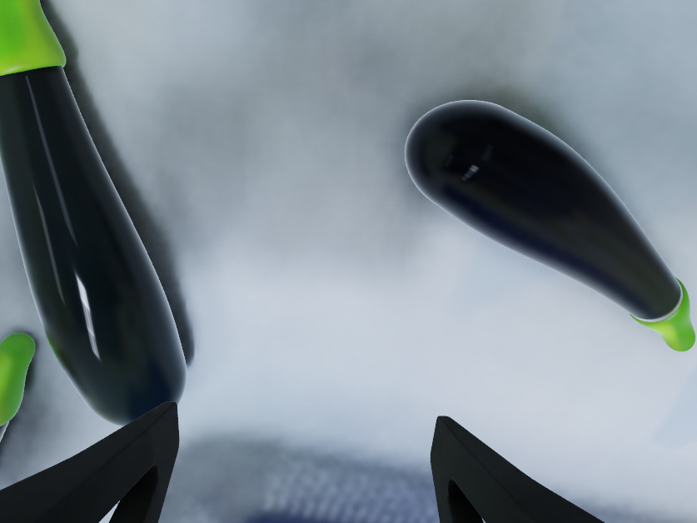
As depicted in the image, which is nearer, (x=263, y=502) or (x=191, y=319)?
(x=191, y=319)

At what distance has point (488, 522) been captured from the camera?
0.081 m

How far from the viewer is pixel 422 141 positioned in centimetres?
15.0

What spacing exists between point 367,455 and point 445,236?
129mm

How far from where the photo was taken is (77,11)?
0.151m

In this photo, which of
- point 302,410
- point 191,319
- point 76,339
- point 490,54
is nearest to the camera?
point 76,339

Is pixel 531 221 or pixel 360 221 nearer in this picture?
pixel 531 221

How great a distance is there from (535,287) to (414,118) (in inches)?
3.99

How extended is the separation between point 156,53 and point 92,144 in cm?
4.1

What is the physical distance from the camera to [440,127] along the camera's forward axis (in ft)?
0.482

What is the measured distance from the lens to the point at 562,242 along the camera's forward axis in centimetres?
16.4

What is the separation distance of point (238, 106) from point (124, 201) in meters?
0.062

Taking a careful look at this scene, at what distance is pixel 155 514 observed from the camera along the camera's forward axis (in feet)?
0.316

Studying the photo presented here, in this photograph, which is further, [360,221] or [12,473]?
[12,473]

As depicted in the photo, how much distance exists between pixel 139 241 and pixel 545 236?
153 millimetres

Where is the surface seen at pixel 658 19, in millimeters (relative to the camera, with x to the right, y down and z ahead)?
(122, -96, 178)

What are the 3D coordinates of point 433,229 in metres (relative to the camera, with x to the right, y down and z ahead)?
(0.038, -0.014, 0.198)

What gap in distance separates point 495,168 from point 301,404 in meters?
0.149

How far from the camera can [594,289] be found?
0.195 meters

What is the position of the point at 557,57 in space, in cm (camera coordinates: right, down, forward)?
(8.3, -8.2, 17.8)

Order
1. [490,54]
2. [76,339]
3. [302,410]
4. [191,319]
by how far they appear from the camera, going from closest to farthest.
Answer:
[76,339] < [490,54] < [191,319] < [302,410]

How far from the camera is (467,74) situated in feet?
0.577

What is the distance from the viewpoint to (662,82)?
0.613ft
